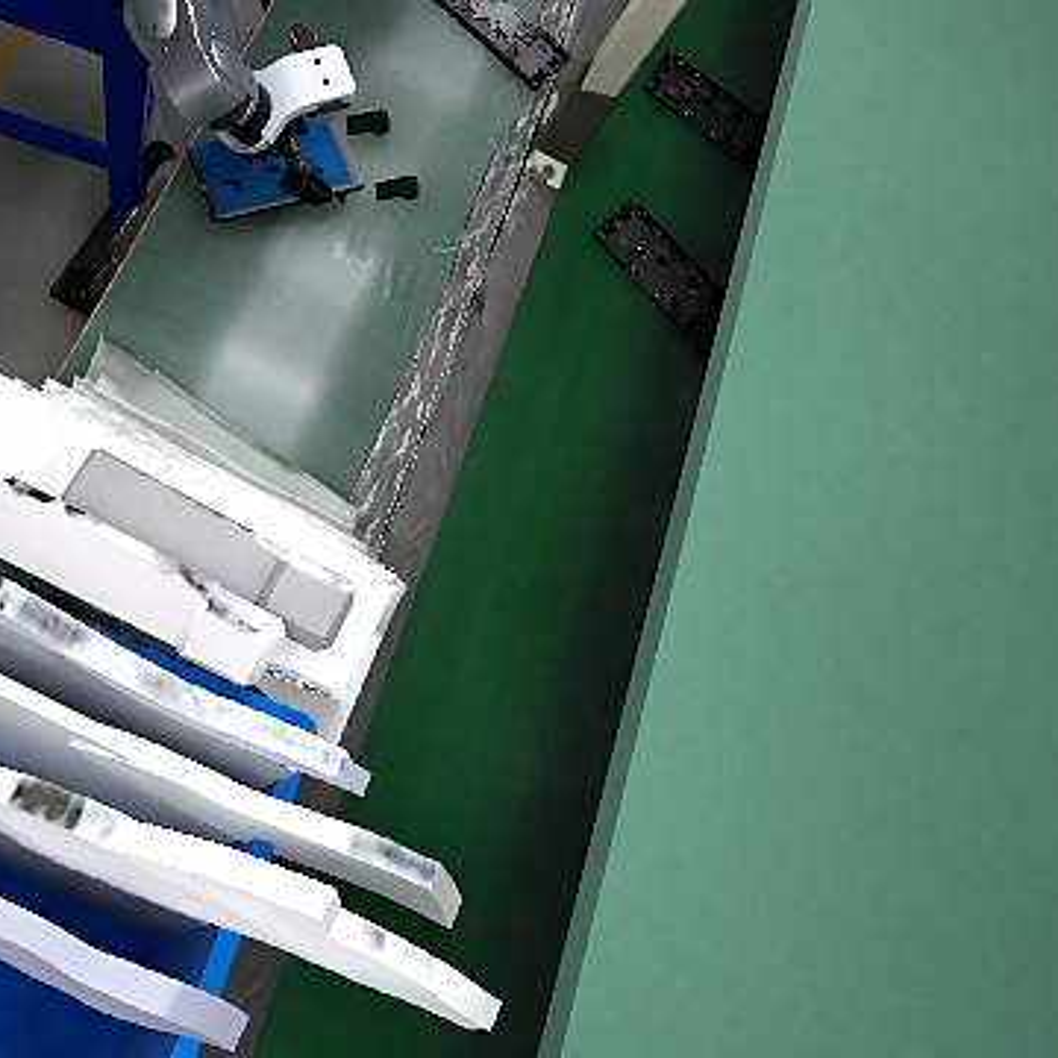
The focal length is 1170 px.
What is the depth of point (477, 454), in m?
1.088
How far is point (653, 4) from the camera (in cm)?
105.3
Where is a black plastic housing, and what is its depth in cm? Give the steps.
Pixel: (633, 257)
Opposite edges: (614, 213), (711, 315)
Size in pixels = sqrt((711 - 614)^2 + (315 - 213)^2) = 141 px
Physical size: about 15.2 cm
Distance = focal length * physical size / size in pixels = 1170 * 15.2 / 141 = 126.1 cm
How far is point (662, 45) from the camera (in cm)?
138.5
